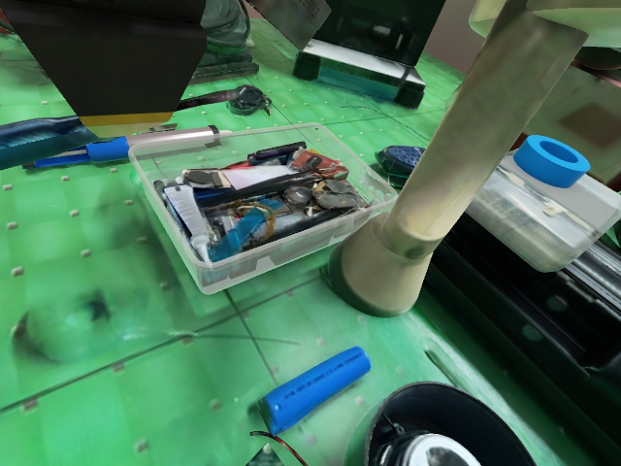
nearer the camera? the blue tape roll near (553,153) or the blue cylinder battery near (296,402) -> the blue cylinder battery
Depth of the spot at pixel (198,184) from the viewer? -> 25.9 cm
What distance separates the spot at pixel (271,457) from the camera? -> 15.9 cm
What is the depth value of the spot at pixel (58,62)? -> 9.6 cm
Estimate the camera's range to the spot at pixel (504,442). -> 18.0 cm
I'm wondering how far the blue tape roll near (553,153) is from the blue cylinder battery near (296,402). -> 29.5 cm
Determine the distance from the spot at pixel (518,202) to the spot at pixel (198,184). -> 24.6 cm
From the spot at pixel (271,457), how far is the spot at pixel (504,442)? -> 13.0 cm
